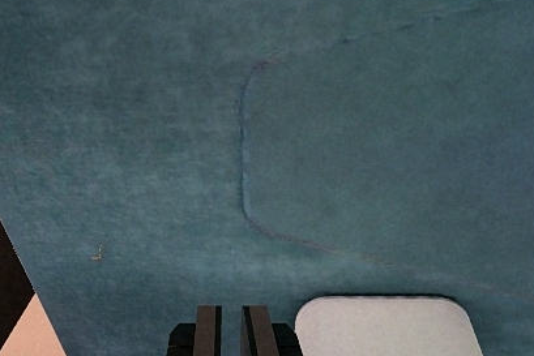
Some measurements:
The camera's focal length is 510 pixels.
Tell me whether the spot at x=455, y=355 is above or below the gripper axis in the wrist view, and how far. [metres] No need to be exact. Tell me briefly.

I'd say 0.13 m down.

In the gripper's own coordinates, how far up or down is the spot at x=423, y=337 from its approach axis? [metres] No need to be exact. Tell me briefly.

You'd move 0.12 m down.

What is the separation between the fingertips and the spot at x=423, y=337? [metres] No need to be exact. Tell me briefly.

Distance is 0.26 m.

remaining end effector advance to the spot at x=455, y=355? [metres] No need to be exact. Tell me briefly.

0.16 m from the fingertips.

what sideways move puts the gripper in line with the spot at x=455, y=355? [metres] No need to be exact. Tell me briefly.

0.16 m to the right.

